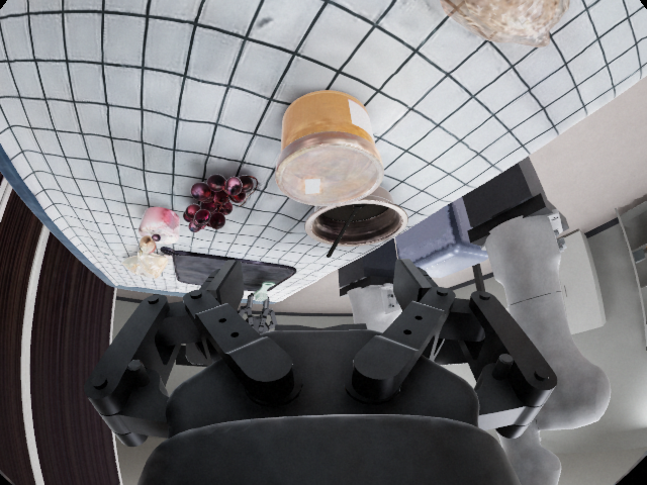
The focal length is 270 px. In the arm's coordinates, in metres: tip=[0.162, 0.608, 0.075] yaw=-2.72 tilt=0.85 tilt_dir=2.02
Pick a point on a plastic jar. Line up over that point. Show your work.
Plastic jar: at (330, 117)
Going straight down, the gripper lands at: (314, 158)
Gap right in the image ~ 0.013 m
Gap up in the image ~ 0.012 m
Image right, in the arm's axes = (cos(yaw), sin(yaw)) = (cos(-2.72), sin(-2.72)) = (-0.912, -0.409)
Image up, in the arm's axes = (-sin(yaw), cos(yaw)) = (0.409, -0.912)
Move = gap right * image right + gap up * image up = 0.013 * (-0.912, -0.409) + 0.012 * (0.409, -0.912) = (-0.007, -0.016) m
Target = tip + move = (0.162, 0.608) + (-0.007, -0.016) = (0.155, 0.592) m
Distance to move = sqrt((-0.007)**2 + (-0.016)**2) = 0.017 m
Lined up before the move (within 0.02 m)? 0.017 < 0.02, so yes
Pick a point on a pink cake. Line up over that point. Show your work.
Pink cake: at (157, 218)
Going straight down, the gripper lands at: (314, 158)
Gap right in the image ~ -0.224 m
Gap up in the image ~ -0.158 m
Image right, in the arm's axes = (cos(yaw), sin(yaw)) = (cos(-2.72), sin(-2.72)) = (-0.912, -0.409)
Image up, in the arm's axes = (-sin(yaw), cos(yaw)) = (0.409, -0.912)
Move = gap right * image right + gap up * image up = -0.224 * (-0.912, -0.409) + (-0.158) * (0.409, -0.912) = (0.140, 0.236) m
Target = tip + move = (0.162, 0.608) + (0.140, 0.236) = (0.302, 0.844) m
Distance to move = sqrt(0.140**2 + 0.236**2) = 0.274 m
Lined up before the move (within 0.02 m)? 0.274 >= 0.02, so no
